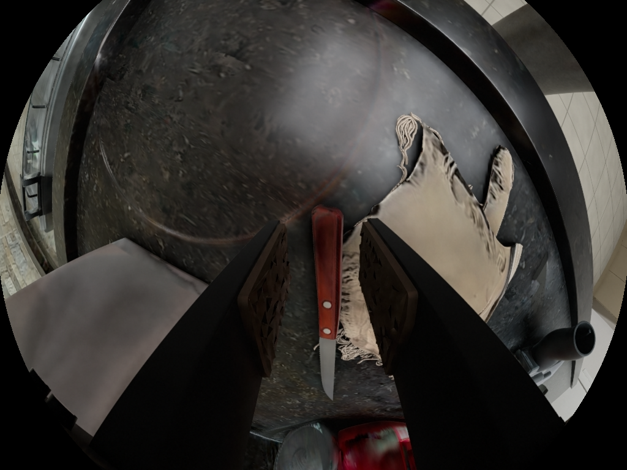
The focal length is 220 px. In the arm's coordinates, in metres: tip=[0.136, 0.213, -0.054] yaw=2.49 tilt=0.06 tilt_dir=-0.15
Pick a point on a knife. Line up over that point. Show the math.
Knife: pixel (325, 240)
Spot straight below the gripper: (326, 223)
Offset right in the picture ~ -0.001 m
Offset up in the picture ~ -0.010 m
Picture right, in the arm's axes = (cos(yaw), sin(yaw)) = (cos(2.49), sin(2.49)) = (-0.795, 0.606)
Picture up, in the arm's axes = (-sin(yaw), cos(yaw)) = (-0.606, -0.795)
Move = offset right * picture right + offset up * picture up = -0.001 * (-0.795, 0.606) + (-0.010) * (-0.606, -0.795) = (0.007, 0.007) m
Goal = tip + move = (0.136, 0.213) + (0.007, 0.007) = (0.143, 0.220) m
Distance to move = sqrt(0.007**2 + 0.007**2) = 0.010 m
Already lined up (within 0.02 m)? 0.010 < 0.02, so yes
